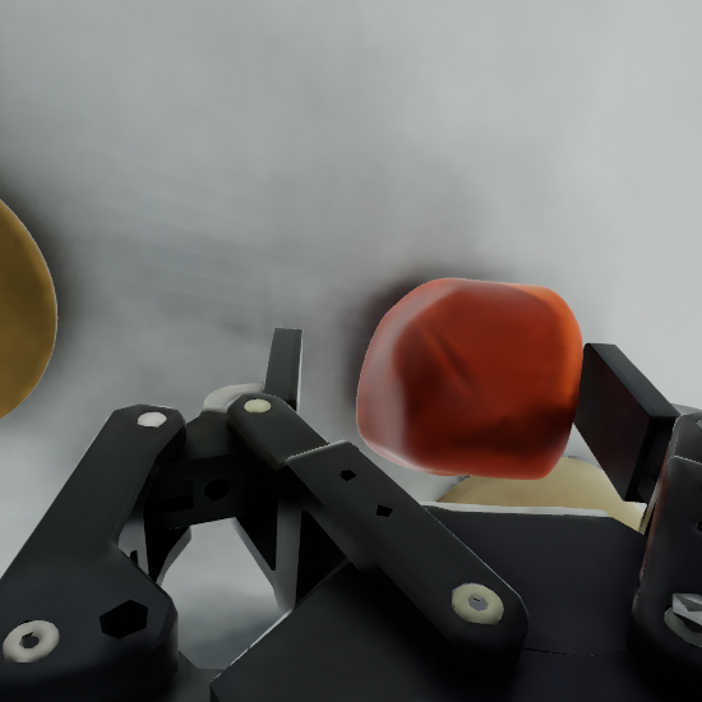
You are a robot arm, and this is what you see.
Still short of the surface at (583,217) after the jaws advance 5 cm straight ahead? Answer: No
With depth held fixed, what translation aligns the gripper with the surface at (419,211), in cm? Answer: 0.4 cm to the left and 3.4 cm up should do it.
How should the jaws travel relative to themselves to get to the surface at (289,238), in cm? Answer: It's 3.9 cm to the left, 2.8 cm up and 1.5 cm forward.
How far left or right should I steer the arm to line up with the surface at (583,217), in cm? Answer: Something like 4.6 cm to the right.
